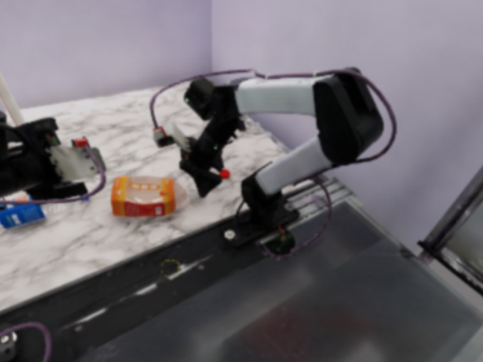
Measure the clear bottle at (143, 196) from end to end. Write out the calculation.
True size ≈ 17.5 cm
Edge pixels: (111, 196), (189, 196)
Size in pixels = 189 - 111 = 78 px
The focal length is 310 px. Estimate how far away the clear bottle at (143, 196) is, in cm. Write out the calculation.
Depth = focal length * true size / size in pixels = 310 * 17.5 / 78 = 69.6 cm
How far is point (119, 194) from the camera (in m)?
0.690
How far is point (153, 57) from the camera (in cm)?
113.6
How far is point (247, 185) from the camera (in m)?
0.661
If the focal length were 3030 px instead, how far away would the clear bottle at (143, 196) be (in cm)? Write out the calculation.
Depth = focal length * true size / size in pixels = 3030 * 17.5 / 78 = 679.8 cm
